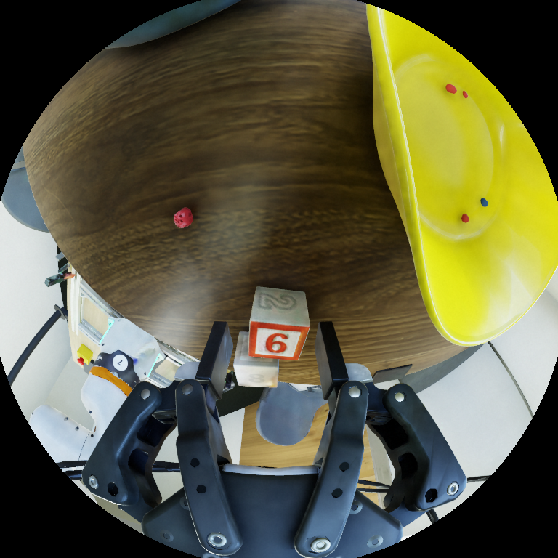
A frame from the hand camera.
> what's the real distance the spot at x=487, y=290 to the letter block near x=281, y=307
12.4 centimetres.
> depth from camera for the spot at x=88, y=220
9.0 centimetres.
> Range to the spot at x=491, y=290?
6.8 centimetres.
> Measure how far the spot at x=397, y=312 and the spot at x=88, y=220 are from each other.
23.7 centimetres.
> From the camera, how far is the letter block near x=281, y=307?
10.3 centimetres.
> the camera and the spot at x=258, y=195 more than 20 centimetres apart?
Nope.
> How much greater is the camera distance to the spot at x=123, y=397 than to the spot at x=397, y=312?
13.8 centimetres.
